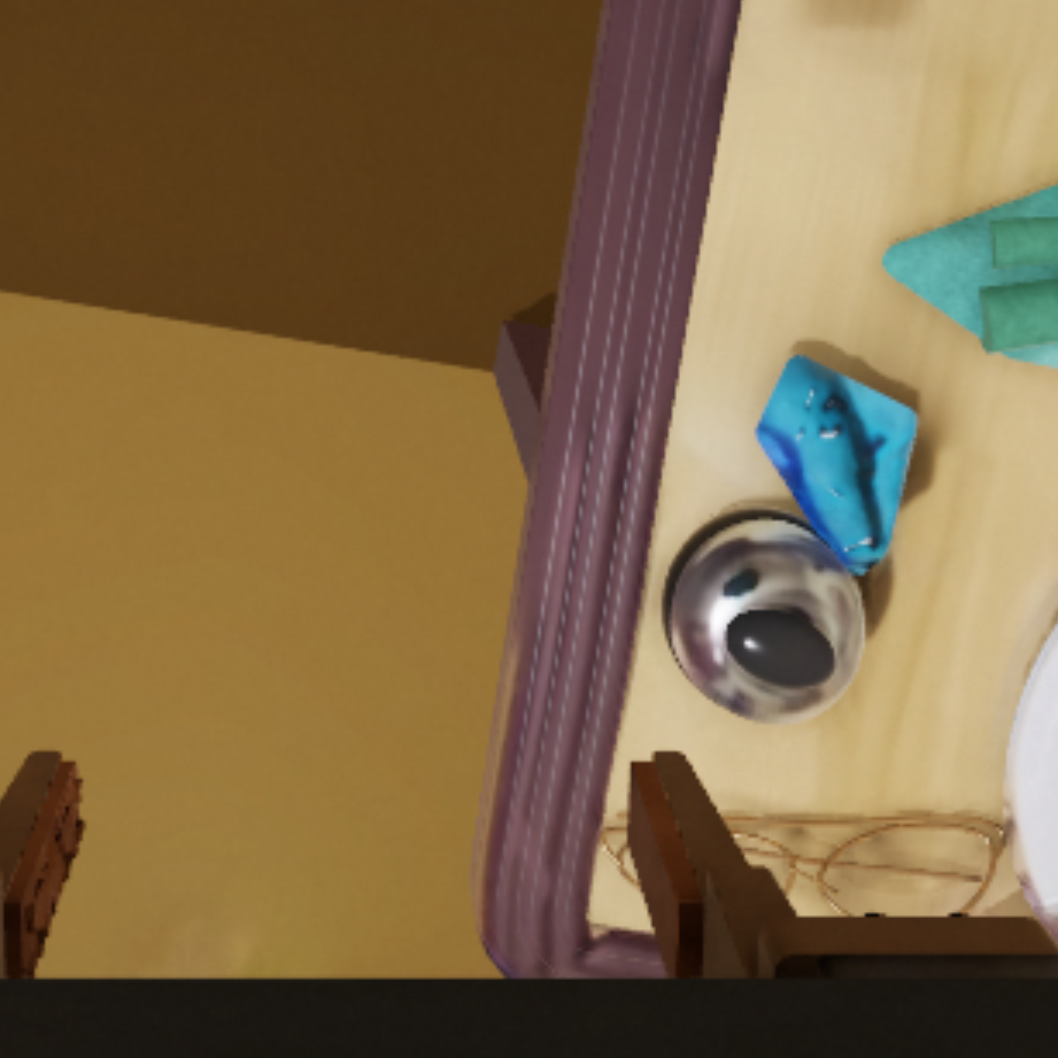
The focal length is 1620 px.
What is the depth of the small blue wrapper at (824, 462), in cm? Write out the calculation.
True size ≈ 5.7 cm
Edge pixels: (755, 428), (899, 500)
Apparent size = √((899 - 755)² + (500 - 428)²) = 161 px
Distance from the camera = focal length · true size / apparent size = 1620 · 5.7 / 161 = 57.4 cm
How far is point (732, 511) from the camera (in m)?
0.583
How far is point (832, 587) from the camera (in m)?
0.567
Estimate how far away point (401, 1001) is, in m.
0.136
